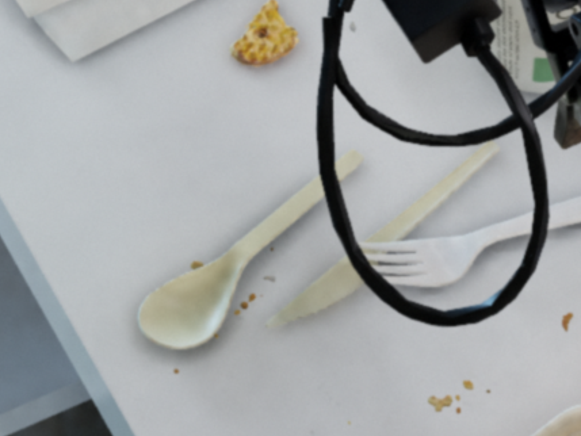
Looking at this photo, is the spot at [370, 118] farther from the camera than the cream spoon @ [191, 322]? No.
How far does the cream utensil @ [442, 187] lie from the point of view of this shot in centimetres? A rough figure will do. 174
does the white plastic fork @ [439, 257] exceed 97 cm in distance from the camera Yes.
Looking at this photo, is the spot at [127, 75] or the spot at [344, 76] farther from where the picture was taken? spot at [127, 75]
